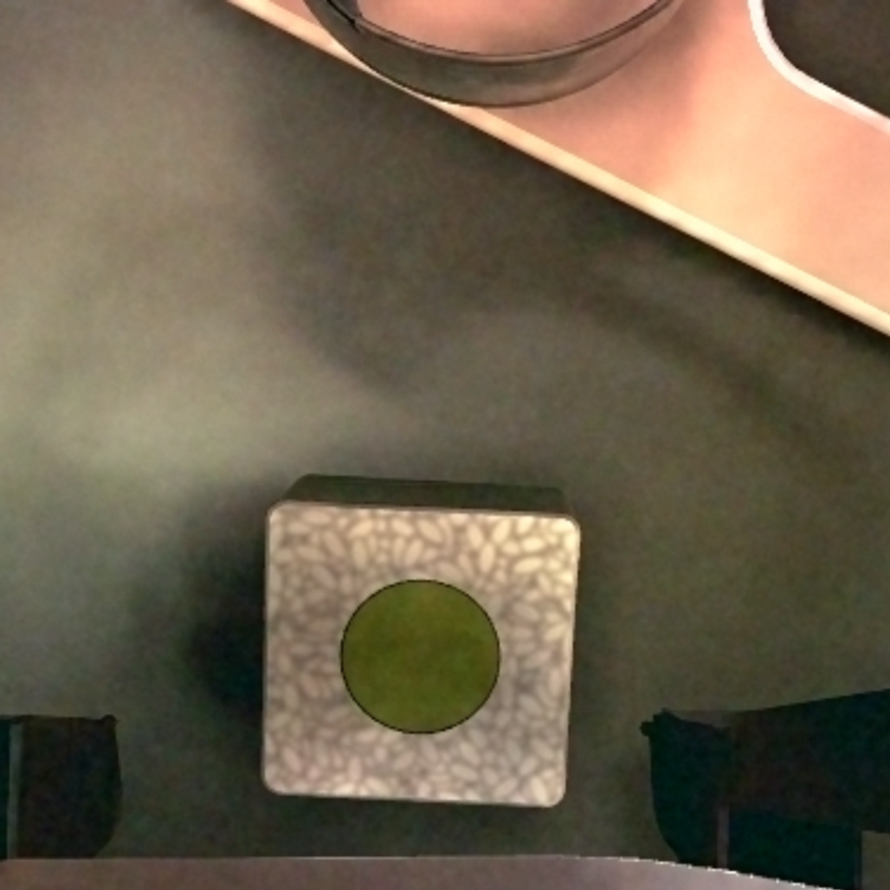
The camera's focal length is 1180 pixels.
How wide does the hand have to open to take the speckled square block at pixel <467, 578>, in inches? About 1.5 inches.
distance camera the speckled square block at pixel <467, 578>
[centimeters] Close to 14.0 centimeters.
